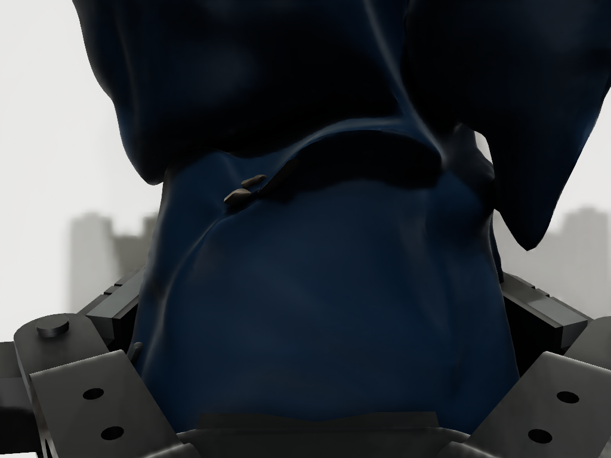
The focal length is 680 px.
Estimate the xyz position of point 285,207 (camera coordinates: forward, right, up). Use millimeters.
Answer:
(107, -3, 3)

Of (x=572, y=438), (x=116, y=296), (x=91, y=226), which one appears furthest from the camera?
(x=91, y=226)

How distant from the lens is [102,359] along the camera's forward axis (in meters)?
0.090

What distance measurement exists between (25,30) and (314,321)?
140 millimetres

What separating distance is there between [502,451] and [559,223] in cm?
12.0

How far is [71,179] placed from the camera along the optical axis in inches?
7.34

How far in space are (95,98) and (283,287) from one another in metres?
0.112

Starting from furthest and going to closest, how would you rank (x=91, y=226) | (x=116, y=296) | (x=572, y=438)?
(x=91, y=226) → (x=116, y=296) → (x=572, y=438)

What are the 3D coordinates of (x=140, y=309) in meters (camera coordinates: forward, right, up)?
(0.117, -0.028, -0.014)

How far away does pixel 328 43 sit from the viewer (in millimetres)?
101

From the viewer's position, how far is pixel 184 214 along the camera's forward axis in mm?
108

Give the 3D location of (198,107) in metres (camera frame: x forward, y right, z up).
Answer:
(0.104, -0.016, 0.019)

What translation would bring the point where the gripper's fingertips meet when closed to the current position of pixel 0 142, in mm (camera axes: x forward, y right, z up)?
(34, -88, 36)

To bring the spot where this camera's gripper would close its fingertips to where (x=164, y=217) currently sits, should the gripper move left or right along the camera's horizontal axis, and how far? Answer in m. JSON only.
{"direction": "left", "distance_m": 0.026}

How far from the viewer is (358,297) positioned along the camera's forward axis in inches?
4.09

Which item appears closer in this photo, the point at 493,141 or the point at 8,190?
the point at 493,141

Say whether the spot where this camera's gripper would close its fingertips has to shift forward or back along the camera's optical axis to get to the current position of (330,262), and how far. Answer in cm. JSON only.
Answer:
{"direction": "back", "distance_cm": 4.9}

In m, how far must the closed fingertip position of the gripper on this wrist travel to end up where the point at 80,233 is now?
0.072

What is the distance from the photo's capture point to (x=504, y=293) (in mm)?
120

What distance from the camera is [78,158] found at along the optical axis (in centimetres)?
18.7

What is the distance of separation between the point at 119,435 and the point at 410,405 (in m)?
0.043

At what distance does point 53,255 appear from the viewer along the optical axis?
18.5 cm

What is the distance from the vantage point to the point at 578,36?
0.314 ft

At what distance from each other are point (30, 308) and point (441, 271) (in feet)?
0.405

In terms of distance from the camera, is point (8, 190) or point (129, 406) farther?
point (8, 190)

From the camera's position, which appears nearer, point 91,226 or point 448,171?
point 448,171

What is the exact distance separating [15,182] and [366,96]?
0.389ft
